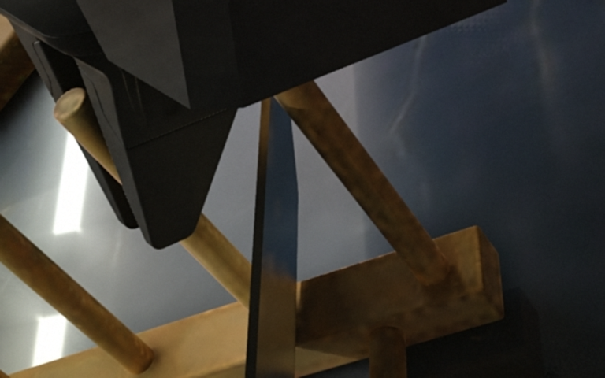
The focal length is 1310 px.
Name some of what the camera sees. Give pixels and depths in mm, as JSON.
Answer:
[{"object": "wooden rack", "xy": [450, 291], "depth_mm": 313}, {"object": "cleaver knife", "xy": [278, 226], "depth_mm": 283}]

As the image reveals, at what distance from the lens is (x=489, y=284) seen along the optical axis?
0.314 metres

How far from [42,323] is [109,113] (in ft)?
0.555

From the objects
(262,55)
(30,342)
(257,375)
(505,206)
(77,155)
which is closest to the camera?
(262,55)

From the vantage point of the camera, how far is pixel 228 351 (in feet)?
1.110

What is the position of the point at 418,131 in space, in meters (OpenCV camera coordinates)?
(0.034, -0.017, 0.385)

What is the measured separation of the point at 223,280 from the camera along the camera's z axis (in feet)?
1.042

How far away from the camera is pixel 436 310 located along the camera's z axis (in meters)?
0.315

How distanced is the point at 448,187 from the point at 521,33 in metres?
0.058

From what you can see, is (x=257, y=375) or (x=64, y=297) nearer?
(x=257, y=375)

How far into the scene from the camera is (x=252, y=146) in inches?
16.53

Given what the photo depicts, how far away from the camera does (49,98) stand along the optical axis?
1.642 feet

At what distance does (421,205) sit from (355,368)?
0.174ft

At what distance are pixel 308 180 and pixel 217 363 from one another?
7.9 centimetres

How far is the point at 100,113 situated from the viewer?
0.885ft

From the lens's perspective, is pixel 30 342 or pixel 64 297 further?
pixel 30 342

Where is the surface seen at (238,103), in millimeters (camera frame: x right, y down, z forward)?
(-9, -12, 186)

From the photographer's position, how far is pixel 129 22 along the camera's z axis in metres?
0.194
